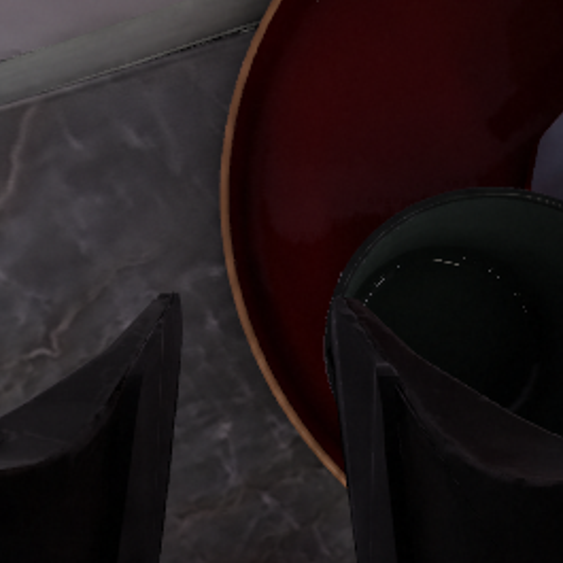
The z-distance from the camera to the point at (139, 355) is 10.6 centimeters.
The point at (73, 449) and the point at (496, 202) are 15.4 centimeters apart.
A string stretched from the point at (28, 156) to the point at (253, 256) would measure 11.1 centimeters.
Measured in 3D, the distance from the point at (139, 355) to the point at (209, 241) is 18.1 centimeters.
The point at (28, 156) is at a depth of 28.9 centimeters.
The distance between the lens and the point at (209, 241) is 28.4 centimeters.
